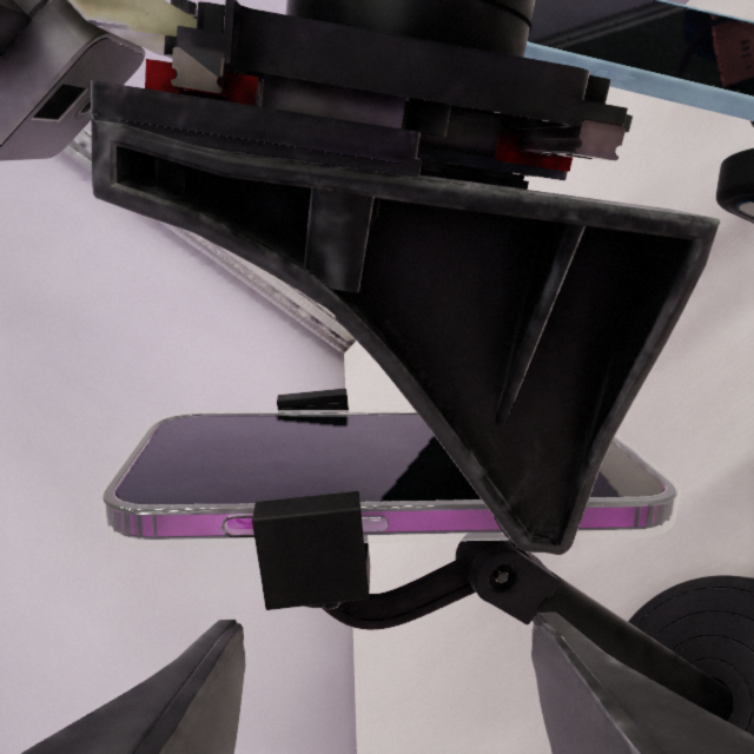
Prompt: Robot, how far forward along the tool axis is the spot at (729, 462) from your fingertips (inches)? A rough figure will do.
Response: 7 inches

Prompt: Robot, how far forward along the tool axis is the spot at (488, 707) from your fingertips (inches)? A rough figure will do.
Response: 9 inches

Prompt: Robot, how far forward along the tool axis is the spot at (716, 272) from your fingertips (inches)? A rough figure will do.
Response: 10 inches

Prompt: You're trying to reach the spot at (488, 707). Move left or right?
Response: right

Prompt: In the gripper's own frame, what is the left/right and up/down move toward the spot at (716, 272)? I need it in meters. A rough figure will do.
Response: 0.21 meters to the right; 0.14 meters up

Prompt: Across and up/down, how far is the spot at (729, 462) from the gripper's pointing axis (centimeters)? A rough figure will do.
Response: 17 centimeters to the right; 3 centimeters up

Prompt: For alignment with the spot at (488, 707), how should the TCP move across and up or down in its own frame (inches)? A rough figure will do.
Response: 2 inches to the right; 4 inches down

